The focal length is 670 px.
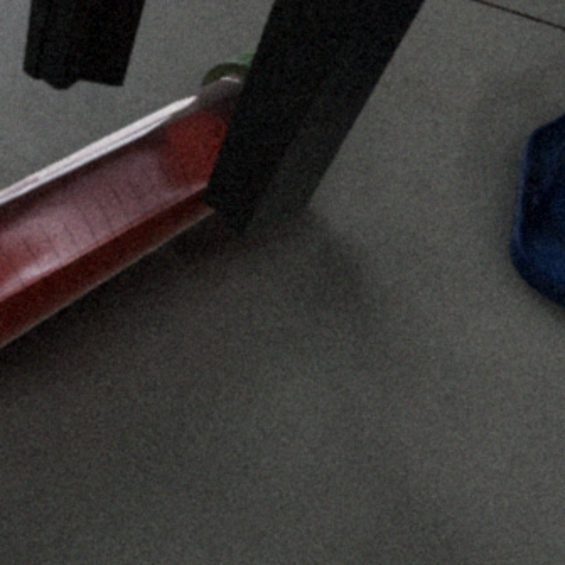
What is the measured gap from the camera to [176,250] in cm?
16.0

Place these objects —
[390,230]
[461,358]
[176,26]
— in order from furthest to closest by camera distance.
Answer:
[176,26] > [390,230] > [461,358]

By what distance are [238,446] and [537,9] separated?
0.798 ft

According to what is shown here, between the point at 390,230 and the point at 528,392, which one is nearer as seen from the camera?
the point at 528,392

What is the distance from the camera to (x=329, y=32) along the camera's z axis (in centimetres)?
10.8

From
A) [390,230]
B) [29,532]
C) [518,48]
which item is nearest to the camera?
[29,532]

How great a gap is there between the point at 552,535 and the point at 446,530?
0.067 ft

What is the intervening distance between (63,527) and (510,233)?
5.29 inches

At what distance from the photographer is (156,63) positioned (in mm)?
213

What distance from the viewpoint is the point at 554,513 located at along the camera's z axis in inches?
5.26

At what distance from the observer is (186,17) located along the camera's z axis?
0.772 feet

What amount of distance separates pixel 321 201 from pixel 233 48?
0.08 metres

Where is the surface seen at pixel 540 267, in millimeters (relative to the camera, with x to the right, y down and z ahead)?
(65, -4, 174)

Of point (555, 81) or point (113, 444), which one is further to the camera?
point (555, 81)

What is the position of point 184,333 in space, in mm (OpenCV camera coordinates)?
(-21, 11, 145)

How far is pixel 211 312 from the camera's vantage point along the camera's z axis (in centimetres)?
15.0

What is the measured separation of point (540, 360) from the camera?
158 millimetres

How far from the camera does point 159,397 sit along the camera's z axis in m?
0.13

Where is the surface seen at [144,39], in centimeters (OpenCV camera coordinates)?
(-4.7, -8.3, 22.1)

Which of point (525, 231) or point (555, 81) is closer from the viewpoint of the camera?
point (525, 231)

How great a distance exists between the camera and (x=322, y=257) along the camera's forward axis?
0.17 metres

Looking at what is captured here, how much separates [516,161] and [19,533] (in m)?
0.17

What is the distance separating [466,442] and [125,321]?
0.247 ft
